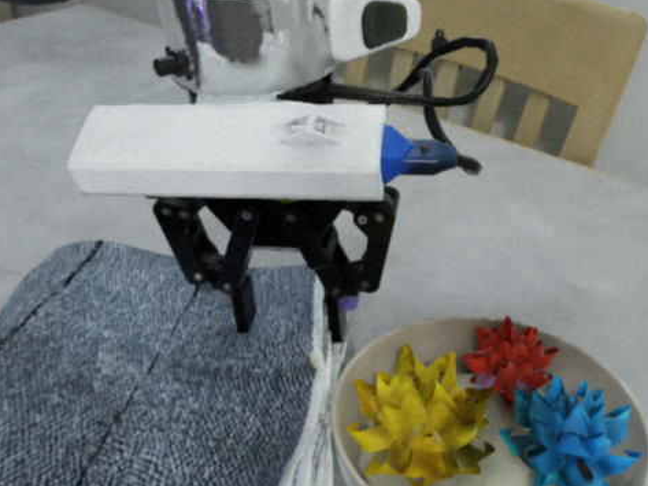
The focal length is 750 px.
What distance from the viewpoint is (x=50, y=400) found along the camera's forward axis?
391mm

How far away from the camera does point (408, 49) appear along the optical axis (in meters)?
0.903

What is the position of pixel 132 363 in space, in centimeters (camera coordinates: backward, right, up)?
(-43.9, -11.0, -6.9)

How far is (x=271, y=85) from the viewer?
351 millimetres

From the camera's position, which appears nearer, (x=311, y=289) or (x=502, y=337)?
(x=502, y=337)

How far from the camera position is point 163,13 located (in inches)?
13.92

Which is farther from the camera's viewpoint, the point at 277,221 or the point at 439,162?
the point at 277,221

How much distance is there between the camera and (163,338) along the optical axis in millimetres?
467

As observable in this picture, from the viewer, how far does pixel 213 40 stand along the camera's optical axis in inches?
13.43

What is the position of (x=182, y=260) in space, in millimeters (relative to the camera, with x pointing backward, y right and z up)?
(-453, -84, -11)

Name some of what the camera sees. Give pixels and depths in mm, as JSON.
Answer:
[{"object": "red gift bow", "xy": [495, 366], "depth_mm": 387}, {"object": "yellow gift bow", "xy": [439, 444], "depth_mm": 334}, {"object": "blue gift bow", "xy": [573, 452], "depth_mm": 320}]

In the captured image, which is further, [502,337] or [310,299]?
[310,299]

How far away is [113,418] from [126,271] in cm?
12.9

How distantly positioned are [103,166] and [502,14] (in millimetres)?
617

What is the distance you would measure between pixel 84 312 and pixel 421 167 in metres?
0.249

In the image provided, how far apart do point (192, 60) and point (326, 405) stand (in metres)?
0.199

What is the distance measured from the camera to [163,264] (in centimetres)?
51.4

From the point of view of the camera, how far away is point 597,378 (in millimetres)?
387
